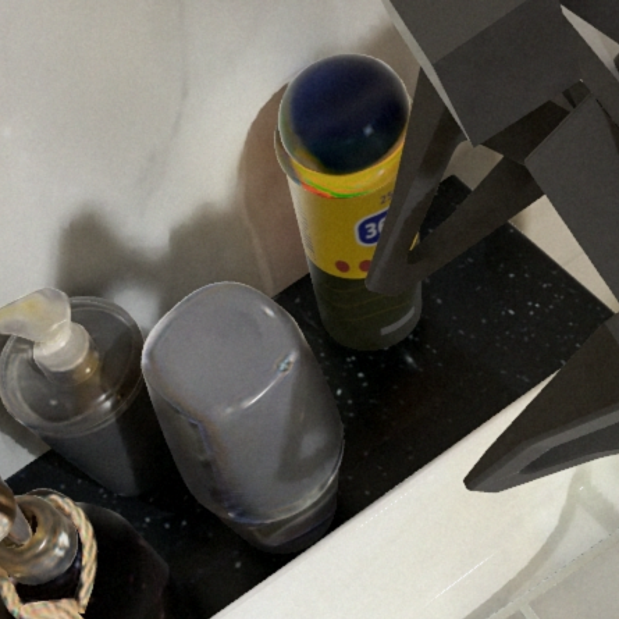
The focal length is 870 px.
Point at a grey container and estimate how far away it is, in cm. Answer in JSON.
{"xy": [251, 411], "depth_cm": 34.1}
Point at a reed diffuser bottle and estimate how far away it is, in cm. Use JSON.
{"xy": [124, 596], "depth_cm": 39.9}
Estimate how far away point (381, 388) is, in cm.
54.2
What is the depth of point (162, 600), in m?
0.435
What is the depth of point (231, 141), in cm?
45.7
